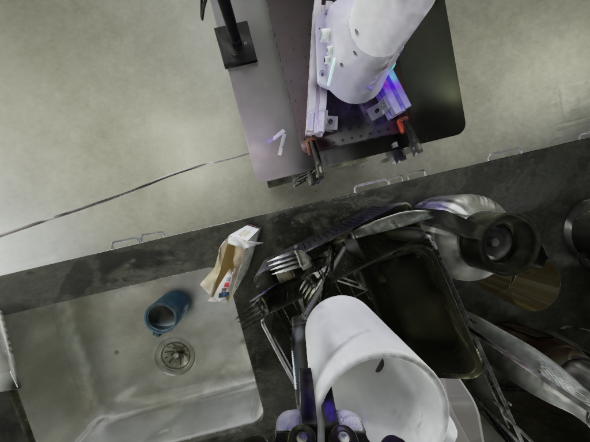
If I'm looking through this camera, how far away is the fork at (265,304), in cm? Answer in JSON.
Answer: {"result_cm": 31.6}
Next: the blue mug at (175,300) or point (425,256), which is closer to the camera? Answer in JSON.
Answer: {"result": "point (425,256)"}
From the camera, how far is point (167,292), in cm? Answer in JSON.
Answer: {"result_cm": 59.9}
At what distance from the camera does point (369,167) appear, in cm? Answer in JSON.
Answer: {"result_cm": 133.8}
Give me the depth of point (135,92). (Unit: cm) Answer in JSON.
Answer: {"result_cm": 125.1}
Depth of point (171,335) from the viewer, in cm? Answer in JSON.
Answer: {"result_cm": 63.1}
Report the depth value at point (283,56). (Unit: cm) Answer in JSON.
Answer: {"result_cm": 54.6}
